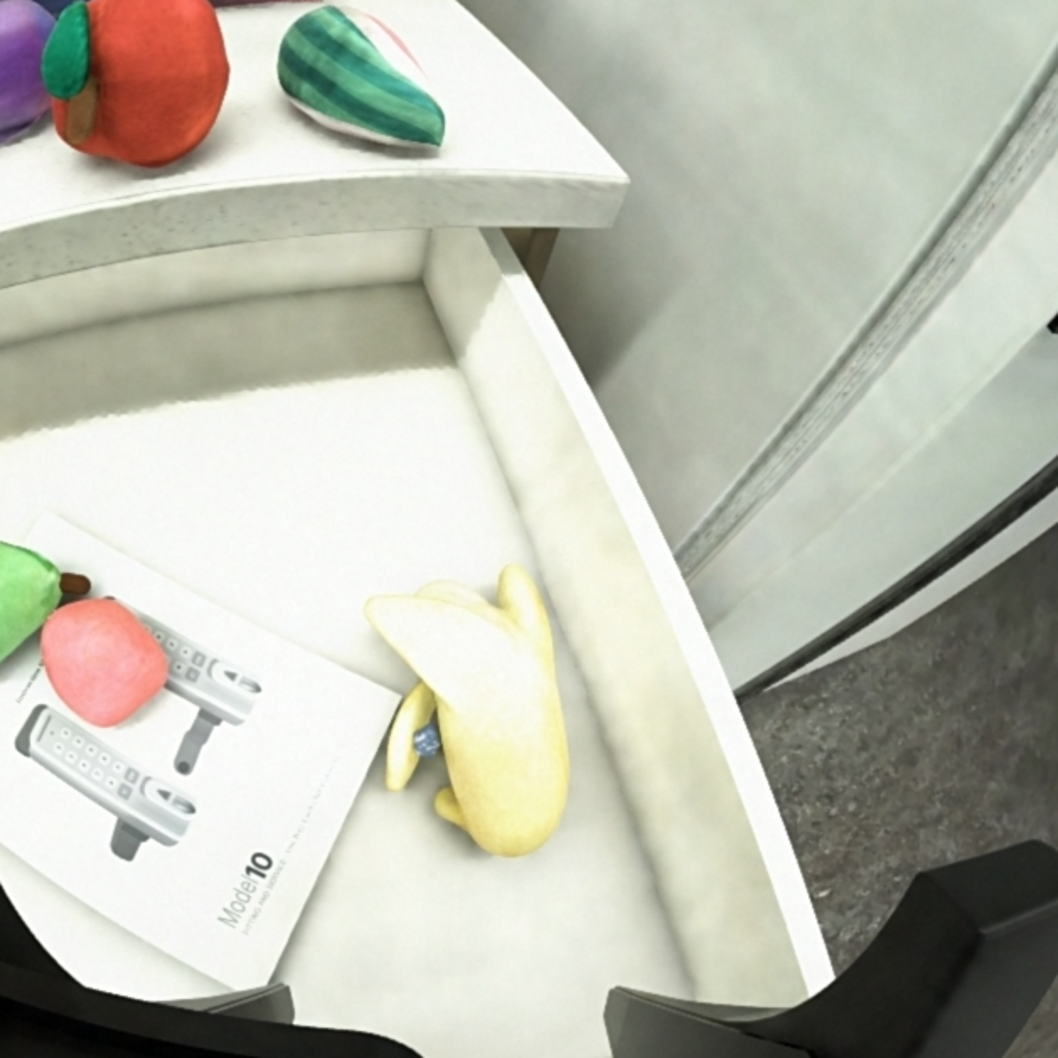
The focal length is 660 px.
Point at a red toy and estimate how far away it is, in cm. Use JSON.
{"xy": [88, 678], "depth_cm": 22.6}
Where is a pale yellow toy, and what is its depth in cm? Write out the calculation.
Location: (438, 637)
Opposite edges: (450, 581), (489, 852)
Size in pixels = √((489 − 450)² + (852 − 581)²) = 274 px
Physical size ≈ 11.7 cm
Distance = focal length × physical size ÷ size in pixels = 660 × 11.7 ÷ 274 = 28.2 cm
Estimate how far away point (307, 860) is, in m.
0.25
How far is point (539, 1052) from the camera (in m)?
0.23
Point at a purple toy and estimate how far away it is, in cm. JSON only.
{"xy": [7, 69], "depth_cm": 17.9}
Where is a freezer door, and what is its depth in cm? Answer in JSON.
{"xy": [1038, 359], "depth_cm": 19.5}
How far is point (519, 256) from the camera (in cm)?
35.7
